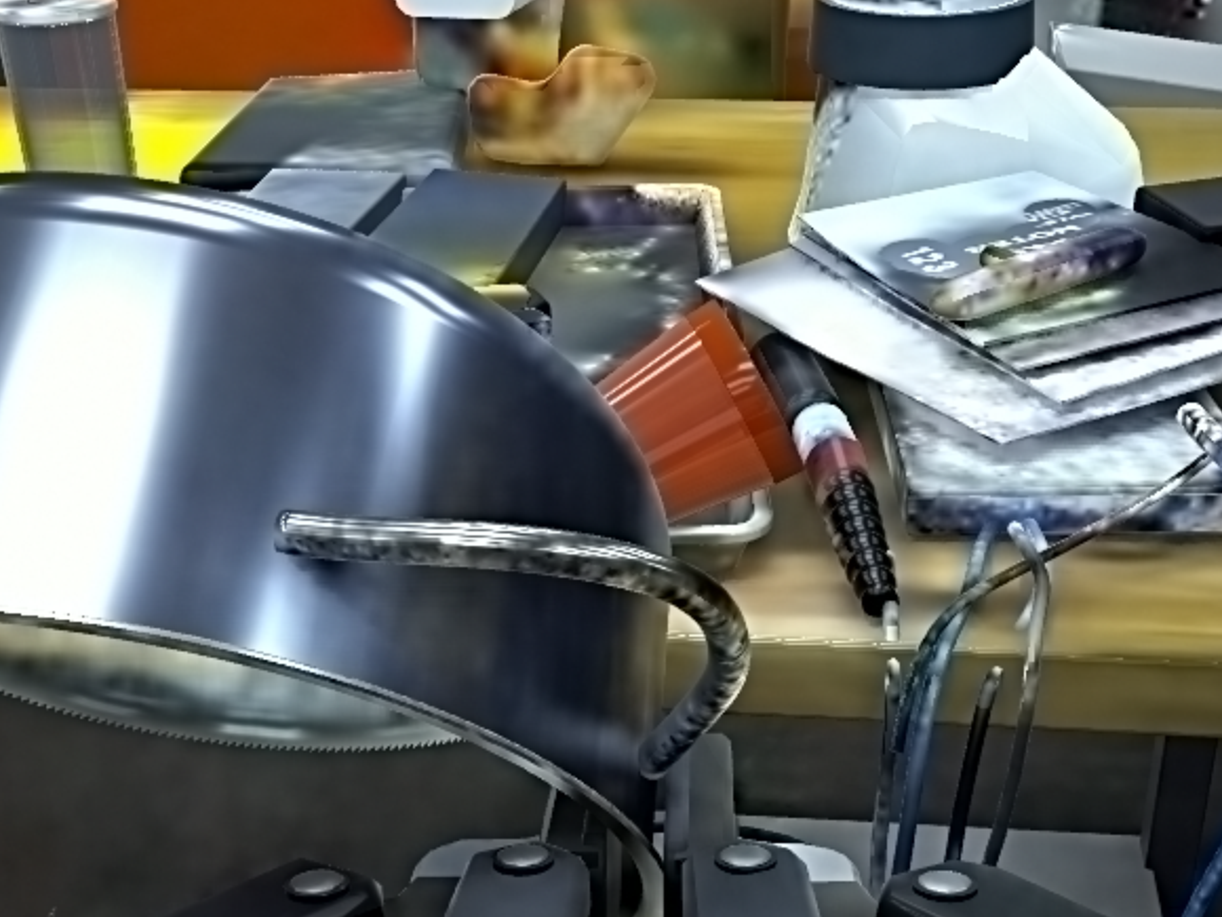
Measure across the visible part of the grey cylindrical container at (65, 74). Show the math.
Physical size ≈ 6.3 cm
Opposite edges: (6, 82), (122, 68)
Apparent size = sqrt((122 - 6)^2 + (82 - 68)^2) = 117 px
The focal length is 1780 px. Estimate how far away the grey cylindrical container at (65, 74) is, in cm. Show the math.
Distance from the camera = focal length * physical size / apparent size = 1780 * 6.3 / 117 = 95.8 cm
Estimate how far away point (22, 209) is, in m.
0.163
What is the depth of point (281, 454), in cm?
15.7
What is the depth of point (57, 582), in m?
0.146
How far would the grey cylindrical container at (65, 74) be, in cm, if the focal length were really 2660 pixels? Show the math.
Distance from the camera = focal length * physical size / apparent size = 2660 * 6.3 / 117 = 143.2 cm
